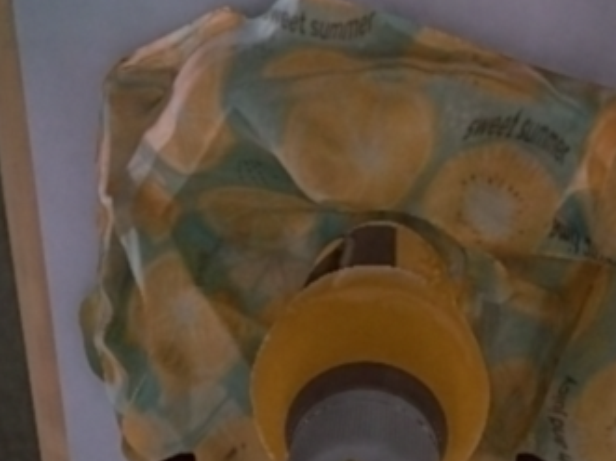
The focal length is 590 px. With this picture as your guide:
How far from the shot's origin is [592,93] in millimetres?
186

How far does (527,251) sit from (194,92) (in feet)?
0.399

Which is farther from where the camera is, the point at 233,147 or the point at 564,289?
the point at 564,289

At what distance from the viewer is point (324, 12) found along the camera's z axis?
18.9 centimetres

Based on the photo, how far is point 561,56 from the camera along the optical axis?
226 mm

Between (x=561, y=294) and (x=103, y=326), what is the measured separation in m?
0.183

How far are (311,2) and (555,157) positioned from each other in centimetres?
9.1

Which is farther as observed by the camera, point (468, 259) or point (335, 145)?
point (468, 259)

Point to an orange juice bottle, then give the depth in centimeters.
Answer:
(345,318), 13.1 centimeters

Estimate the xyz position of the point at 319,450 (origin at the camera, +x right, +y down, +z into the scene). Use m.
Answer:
(0.002, 0.039, 0.103)

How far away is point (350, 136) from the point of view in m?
0.164

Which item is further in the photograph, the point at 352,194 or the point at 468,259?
the point at 468,259

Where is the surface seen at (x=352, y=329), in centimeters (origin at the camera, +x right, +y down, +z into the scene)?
(1.0, 2.2, 12.9)

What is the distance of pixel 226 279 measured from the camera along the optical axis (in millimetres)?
235

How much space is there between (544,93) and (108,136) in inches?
5.74

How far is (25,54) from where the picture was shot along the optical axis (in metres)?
0.259

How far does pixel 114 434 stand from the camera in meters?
0.296

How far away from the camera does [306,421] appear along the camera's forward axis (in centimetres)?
11.8
